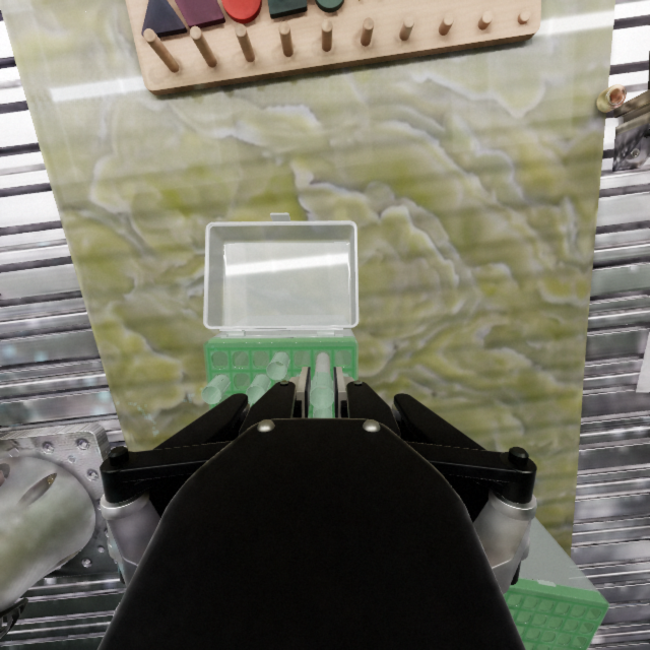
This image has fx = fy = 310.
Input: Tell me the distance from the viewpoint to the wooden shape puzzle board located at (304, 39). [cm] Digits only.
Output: 30.3
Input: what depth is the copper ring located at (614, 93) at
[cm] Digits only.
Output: 31.8
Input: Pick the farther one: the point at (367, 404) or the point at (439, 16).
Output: point at (439, 16)
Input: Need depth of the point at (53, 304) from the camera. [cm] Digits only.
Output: 36.9
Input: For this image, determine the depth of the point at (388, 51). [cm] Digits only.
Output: 30.6
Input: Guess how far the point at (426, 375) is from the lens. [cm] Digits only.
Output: 38.9
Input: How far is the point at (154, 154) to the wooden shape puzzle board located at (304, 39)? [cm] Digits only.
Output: 19.4
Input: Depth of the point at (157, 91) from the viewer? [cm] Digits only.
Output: 31.5
